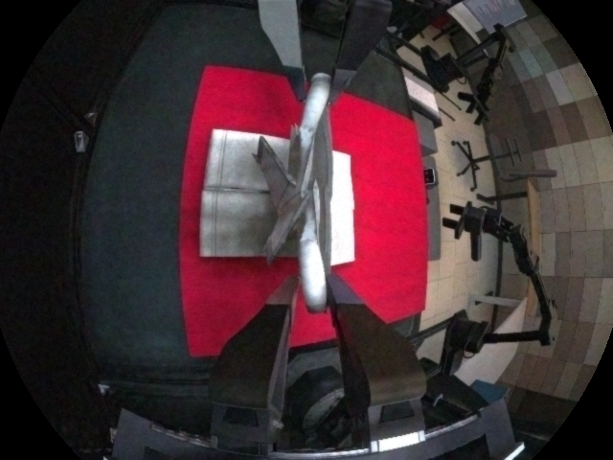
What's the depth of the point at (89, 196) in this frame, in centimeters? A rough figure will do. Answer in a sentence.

The depth of the point at (89, 196) is 24 cm.

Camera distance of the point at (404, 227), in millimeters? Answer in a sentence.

Looking through the camera, the point at (404, 227) is about 379 mm away.

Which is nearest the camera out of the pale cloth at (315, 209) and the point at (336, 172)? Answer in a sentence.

Looking at the pale cloth at (315, 209) and the point at (336, 172), what sits nearer the lens is the pale cloth at (315, 209).

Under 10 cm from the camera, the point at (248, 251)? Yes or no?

no

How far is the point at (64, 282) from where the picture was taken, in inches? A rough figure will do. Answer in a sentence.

The point at (64, 282) is at a depth of 8 in.

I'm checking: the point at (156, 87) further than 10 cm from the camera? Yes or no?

yes

